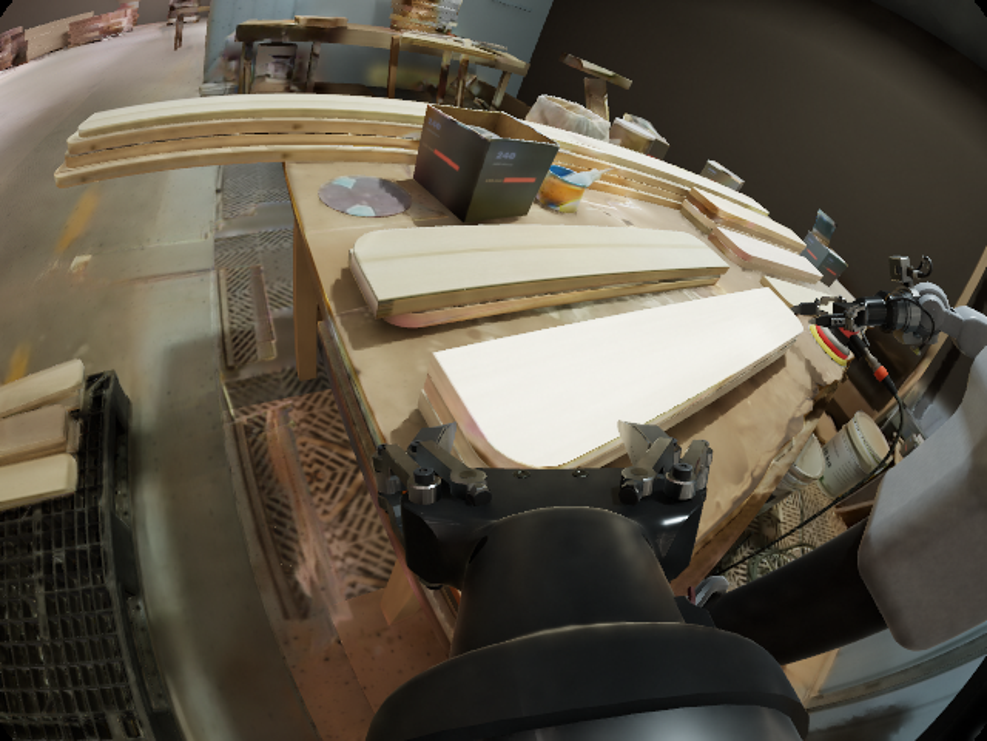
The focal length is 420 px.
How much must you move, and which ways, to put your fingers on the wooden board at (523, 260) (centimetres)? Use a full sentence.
I can touch the wooden board at (523, 260) with my fingertips by moving 0.5 cm to the left, 10.6 cm up and 19.1 cm forward.

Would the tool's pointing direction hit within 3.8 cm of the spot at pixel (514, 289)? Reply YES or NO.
NO

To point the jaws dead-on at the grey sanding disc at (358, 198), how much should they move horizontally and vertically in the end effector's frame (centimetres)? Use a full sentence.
Relative to where the gripper currently aims, the grey sanding disc at (358, 198) lies 20.4 cm to the left and 19.5 cm up.

